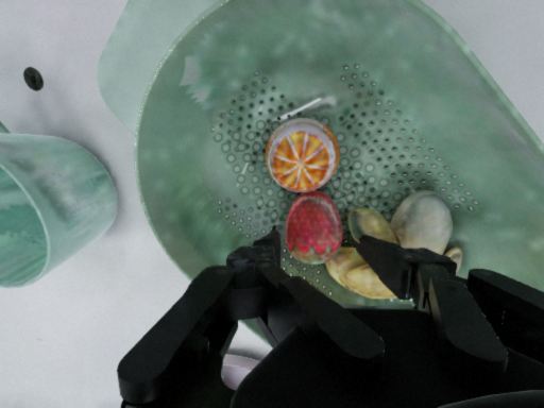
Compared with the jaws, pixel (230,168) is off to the left.
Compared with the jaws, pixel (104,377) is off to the left.
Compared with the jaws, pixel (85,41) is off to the left.
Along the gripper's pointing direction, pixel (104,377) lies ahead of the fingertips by one hundred eighteen millimetres.
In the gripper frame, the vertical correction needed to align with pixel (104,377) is two hundred sixty-seven millimetres down.
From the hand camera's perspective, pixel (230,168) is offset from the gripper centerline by fifty-five millimetres up.
